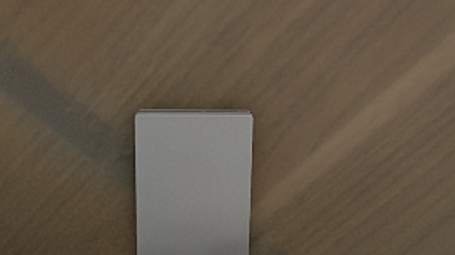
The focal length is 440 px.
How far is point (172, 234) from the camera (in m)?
0.209
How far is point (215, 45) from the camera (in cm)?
18.7
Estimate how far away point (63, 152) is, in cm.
20.4
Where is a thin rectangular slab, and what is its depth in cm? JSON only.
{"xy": [211, 212], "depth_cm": 20.5}
